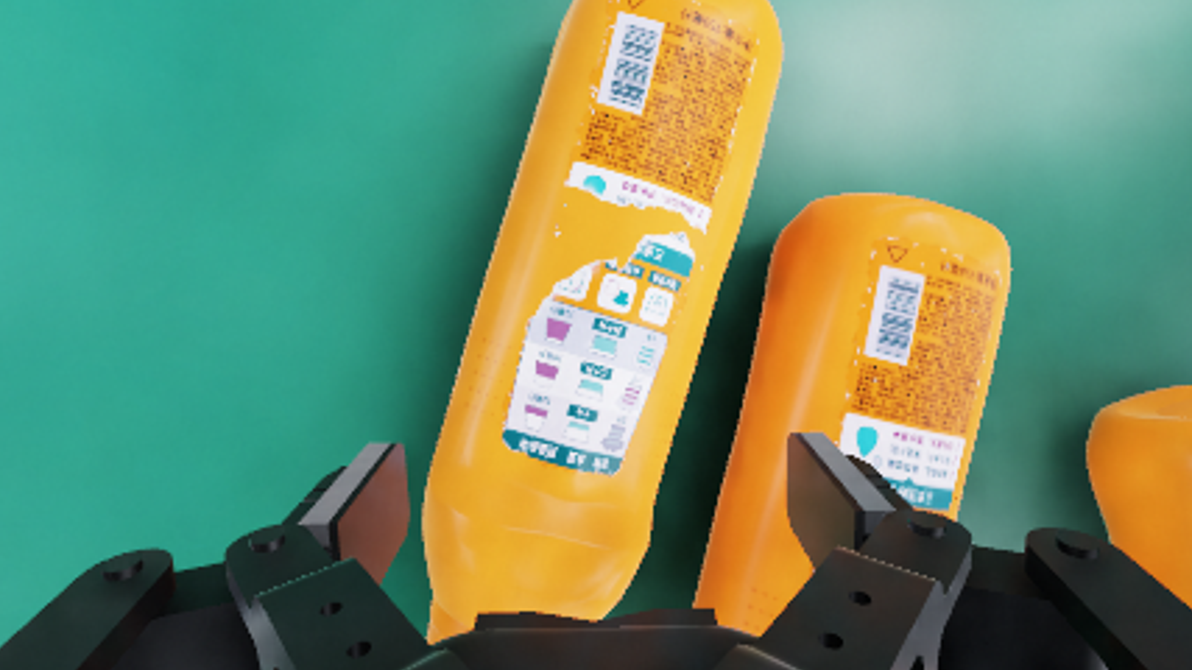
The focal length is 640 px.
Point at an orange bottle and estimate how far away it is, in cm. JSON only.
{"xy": [531, 400], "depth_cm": 21.0}
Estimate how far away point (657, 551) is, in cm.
27.7
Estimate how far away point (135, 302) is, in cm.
24.8
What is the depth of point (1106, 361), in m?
0.32
